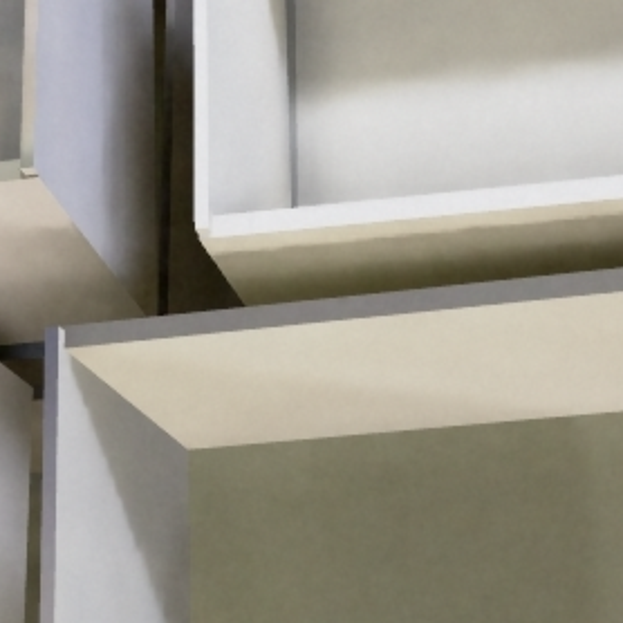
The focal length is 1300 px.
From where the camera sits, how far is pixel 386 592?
0.172m

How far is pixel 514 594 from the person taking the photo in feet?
0.556

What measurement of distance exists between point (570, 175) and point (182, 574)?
0.079m

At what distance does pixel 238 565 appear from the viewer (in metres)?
0.177

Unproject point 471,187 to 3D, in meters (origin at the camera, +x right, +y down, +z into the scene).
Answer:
(0.023, -0.018, 0.190)

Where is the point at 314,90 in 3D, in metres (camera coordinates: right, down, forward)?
(0.000, -0.034, 0.199)

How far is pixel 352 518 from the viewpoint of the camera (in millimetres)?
176

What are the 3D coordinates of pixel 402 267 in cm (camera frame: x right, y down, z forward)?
(1.0, -0.5, 15.0)

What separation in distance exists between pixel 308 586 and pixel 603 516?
0.132 ft

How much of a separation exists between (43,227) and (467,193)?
5.2cm

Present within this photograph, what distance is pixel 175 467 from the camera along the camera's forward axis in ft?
0.577

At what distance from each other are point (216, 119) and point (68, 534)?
0.049 metres

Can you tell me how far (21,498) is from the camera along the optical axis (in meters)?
0.181

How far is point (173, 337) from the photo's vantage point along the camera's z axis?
0.135 meters

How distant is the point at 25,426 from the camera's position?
185mm

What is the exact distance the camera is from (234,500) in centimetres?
18.0
